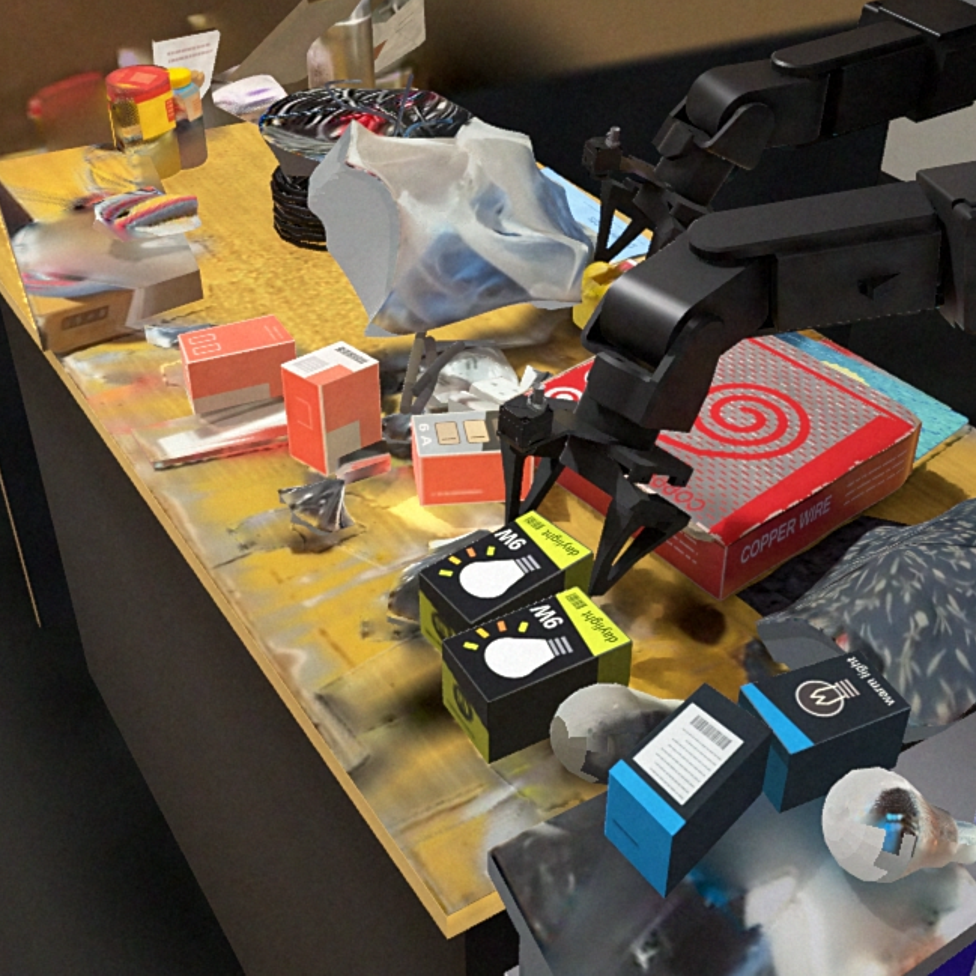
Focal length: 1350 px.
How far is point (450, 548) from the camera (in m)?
0.972
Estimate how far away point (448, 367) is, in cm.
117.1
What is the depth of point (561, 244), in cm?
118.3
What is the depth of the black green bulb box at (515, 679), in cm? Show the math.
Physical size ≈ 12.2 cm
Edges: (448, 709), (623, 633)
Size in the image = √((623 - 448)² + (709 - 633)²) = 191 px
Depth = focal length · physical size / size in the image = 1350 · 12.2 / 191 = 86.2 cm
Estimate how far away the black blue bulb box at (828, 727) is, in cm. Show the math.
Physical size ≈ 8.4 cm
Edges: (770, 746), (907, 703)
Size in the image = √((907 - 770)² + (746 - 703)²) = 144 px
Depth = focal length · physical size / size in the image = 1350 · 8.4 / 144 = 78.8 cm
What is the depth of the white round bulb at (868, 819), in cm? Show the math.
Physical size ≈ 6.8 cm
Edges: (828, 793), (940, 867)
Size in the image = √((940 - 828)² + (867 - 793)²) = 134 px
Depth = focal length · physical size / size in the image = 1350 · 6.8 / 134 = 68.5 cm
